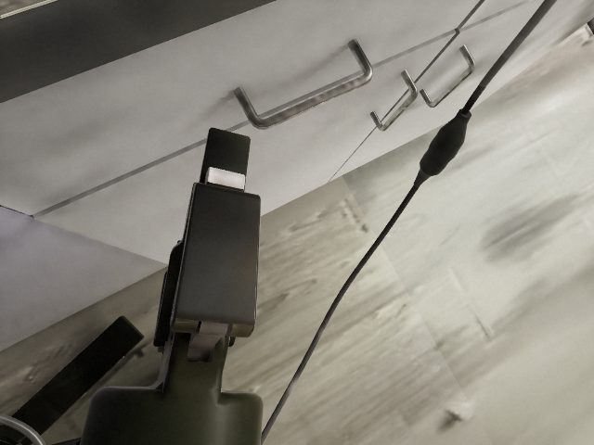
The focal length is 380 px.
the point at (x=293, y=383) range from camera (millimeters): 565
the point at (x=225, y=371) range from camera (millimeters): 914
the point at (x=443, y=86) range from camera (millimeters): 575
